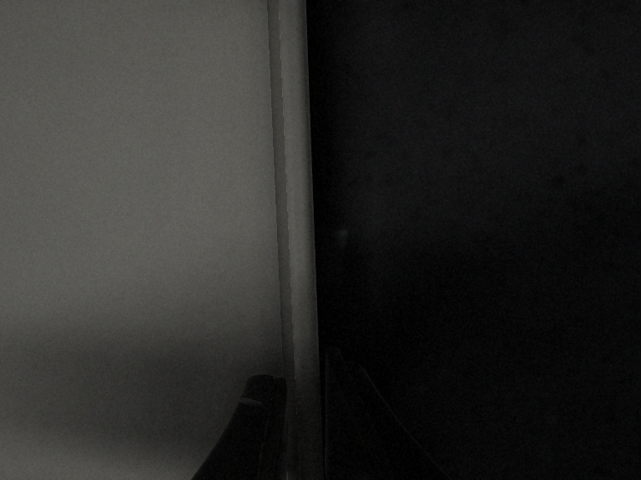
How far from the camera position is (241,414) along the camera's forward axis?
0.334 feet

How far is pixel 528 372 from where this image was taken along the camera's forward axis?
0.416ft

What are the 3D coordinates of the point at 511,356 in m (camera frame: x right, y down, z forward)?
(0.034, 0.021, 0.126)

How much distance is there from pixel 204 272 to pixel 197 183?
16mm

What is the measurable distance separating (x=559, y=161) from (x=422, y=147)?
0.075 feet

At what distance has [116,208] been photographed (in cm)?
12.0

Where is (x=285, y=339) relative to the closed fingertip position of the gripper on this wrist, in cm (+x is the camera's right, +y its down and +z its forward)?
(-0.3, -1.2, 0.0)

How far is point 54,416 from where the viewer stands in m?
0.13

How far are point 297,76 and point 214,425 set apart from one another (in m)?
0.07

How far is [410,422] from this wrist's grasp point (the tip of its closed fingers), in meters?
0.02

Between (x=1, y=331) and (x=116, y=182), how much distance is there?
0.04m

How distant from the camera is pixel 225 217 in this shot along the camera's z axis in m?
0.12

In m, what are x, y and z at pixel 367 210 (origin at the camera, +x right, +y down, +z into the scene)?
(0.008, -0.005, 0.122)

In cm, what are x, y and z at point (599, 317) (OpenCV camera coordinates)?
(4.9, 1.4, 12.4)

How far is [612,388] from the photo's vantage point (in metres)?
0.13

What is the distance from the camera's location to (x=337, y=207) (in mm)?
122

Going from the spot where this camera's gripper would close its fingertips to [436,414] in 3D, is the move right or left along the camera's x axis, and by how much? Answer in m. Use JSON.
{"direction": "right", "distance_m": 0.024}

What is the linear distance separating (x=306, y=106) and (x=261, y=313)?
4.0 centimetres

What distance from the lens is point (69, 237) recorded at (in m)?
0.12

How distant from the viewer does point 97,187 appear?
0.391ft

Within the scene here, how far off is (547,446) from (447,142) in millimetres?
59
